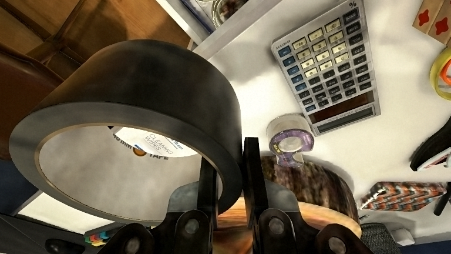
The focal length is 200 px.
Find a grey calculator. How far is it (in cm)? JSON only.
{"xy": [306, 52], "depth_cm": 17.2}
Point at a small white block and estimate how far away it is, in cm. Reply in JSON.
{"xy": [399, 236], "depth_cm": 46.6}
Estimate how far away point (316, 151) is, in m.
0.283
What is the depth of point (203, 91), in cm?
8.2
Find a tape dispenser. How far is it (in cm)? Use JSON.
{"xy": [282, 128], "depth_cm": 22.3}
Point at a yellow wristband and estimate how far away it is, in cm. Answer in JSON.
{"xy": [433, 76], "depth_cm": 18.7}
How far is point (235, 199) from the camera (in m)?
0.102
